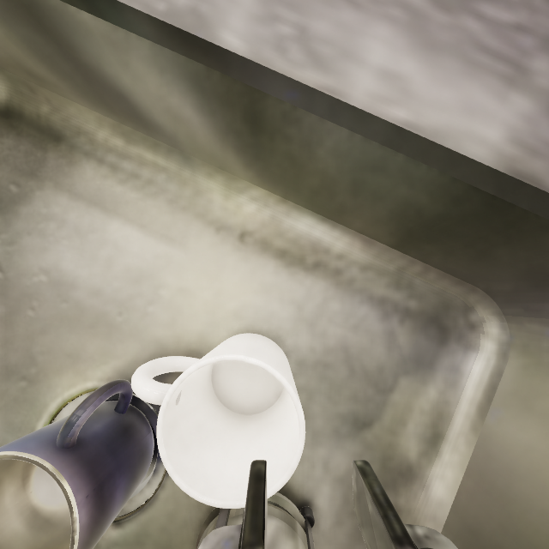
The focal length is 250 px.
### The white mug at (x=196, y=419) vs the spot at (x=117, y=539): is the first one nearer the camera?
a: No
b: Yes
b

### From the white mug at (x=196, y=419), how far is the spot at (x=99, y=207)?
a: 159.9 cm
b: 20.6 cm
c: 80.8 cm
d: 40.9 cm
b

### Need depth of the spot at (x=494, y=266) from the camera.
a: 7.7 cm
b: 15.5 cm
b

